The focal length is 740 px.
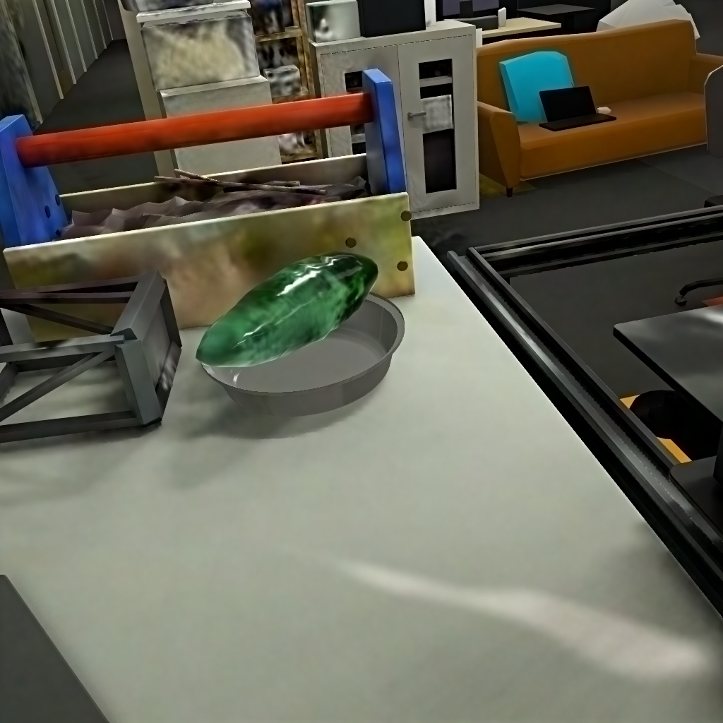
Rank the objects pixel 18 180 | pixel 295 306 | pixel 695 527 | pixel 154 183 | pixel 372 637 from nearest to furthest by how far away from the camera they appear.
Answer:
pixel 372 637 < pixel 695 527 < pixel 295 306 < pixel 18 180 < pixel 154 183

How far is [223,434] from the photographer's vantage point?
0.366 metres

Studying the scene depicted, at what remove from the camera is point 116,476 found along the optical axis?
1.131 feet

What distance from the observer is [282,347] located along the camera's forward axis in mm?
367

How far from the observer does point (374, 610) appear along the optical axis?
0.261 metres

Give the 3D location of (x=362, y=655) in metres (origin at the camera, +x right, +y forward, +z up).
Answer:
(0.000, 0.245, -0.098)

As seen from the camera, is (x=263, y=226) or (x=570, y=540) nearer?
(x=570, y=540)

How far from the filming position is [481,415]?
358mm

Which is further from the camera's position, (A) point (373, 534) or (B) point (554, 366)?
(B) point (554, 366)

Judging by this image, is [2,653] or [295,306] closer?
[2,653]

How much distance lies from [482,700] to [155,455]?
0.197 m

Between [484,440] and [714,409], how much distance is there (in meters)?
0.159

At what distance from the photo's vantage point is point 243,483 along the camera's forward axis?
0.331m

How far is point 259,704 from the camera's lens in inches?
9.17

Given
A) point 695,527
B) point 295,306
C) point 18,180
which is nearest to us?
point 695,527

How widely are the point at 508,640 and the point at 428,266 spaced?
321 millimetres

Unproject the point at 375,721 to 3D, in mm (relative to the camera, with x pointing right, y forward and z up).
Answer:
(4, 224, -109)

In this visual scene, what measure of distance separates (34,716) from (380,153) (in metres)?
0.354

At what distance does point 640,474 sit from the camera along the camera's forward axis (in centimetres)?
30.2

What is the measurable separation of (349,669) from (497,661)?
48 mm

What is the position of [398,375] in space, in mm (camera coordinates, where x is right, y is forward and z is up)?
(20, 398, -8)

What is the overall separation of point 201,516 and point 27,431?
0.117 meters

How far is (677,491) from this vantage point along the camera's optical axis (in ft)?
0.978
